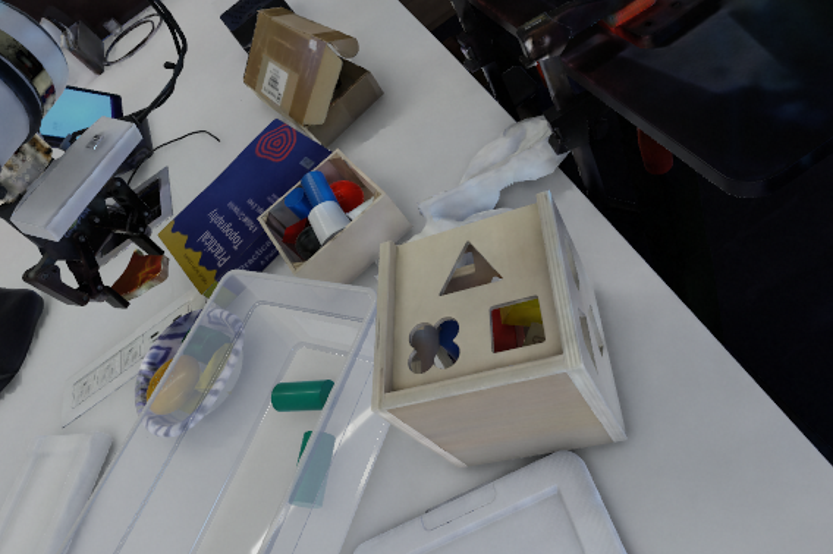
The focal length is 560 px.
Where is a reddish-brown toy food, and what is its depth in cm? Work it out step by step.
Pixel: (141, 279)
Edges: (128, 300), (156, 255)
Size in the image = sqrt((156 - 128)^2 + (300 - 255)^2) = 53 px
Physical size ≈ 6.0 cm
Distance = focal length * physical size / size in the image = 560 * 6.0 / 53 = 63.4 cm
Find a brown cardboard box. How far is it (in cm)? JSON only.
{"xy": [301, 72], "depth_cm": 80.2}
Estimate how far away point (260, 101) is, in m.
0.996
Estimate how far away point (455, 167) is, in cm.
67.6
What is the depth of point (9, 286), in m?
1.009
